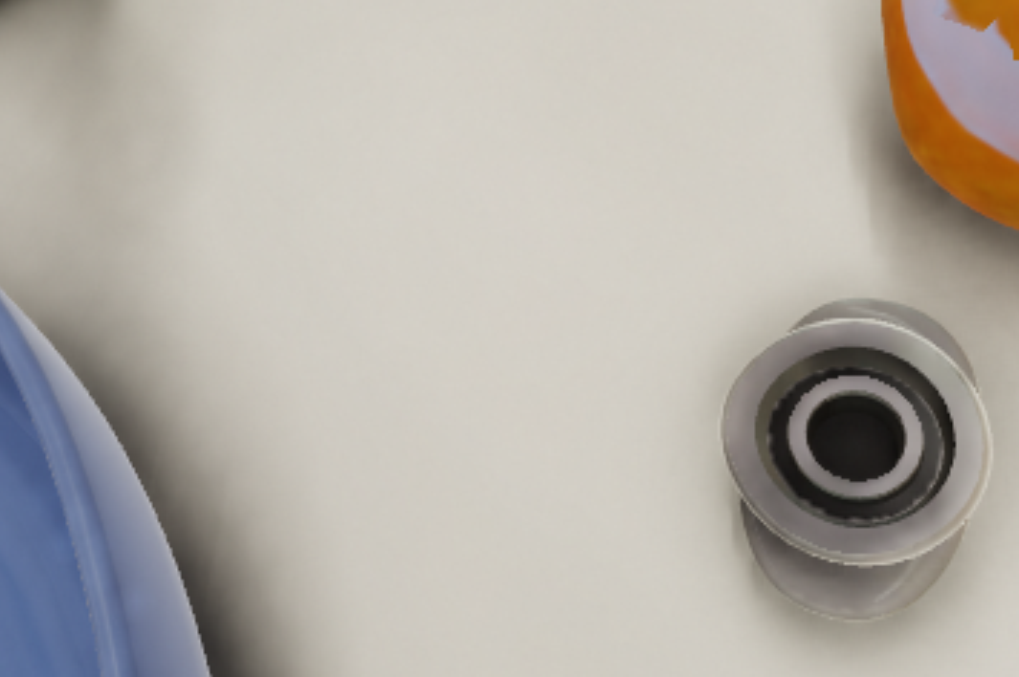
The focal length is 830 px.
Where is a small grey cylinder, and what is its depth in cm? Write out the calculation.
Pixel: (865, 446)
Edges: (818, 307), (904, 607)
Span in the image = √((904 - 818)² + (607 - 307)²) = 312 px
Physical span ≈ 2.9 cm
Distance = focal length × physical span / span in the image = 830 × 2.9 / 312 = 7.7 cm
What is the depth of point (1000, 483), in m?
0.082
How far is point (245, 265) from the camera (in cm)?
13.4
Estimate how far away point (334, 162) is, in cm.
13.3
